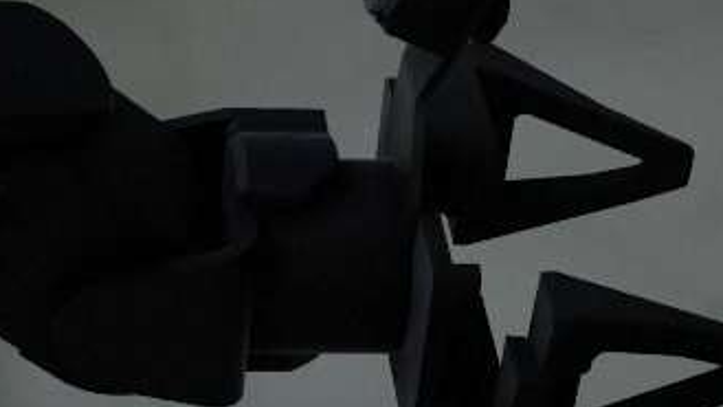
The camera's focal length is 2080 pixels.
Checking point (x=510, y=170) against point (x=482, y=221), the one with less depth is point (x=482, y=221).
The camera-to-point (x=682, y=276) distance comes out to 0.966 metres.
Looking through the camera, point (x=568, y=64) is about 1.118 metres away.
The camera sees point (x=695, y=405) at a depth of 0.585 metres.
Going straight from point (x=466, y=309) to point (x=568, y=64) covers 0.574 metres.
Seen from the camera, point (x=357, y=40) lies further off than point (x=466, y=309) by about 0.621 metres.
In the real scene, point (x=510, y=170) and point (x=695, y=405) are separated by 0.476 metres, point to point.
